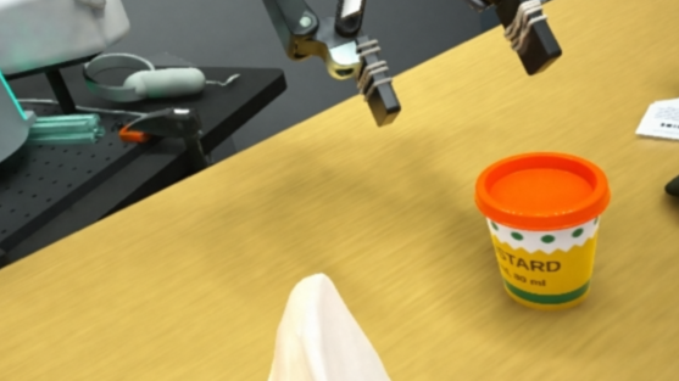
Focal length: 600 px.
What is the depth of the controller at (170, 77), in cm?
77.6
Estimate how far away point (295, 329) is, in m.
0.128
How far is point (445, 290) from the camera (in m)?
0.288
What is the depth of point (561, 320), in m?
0.254
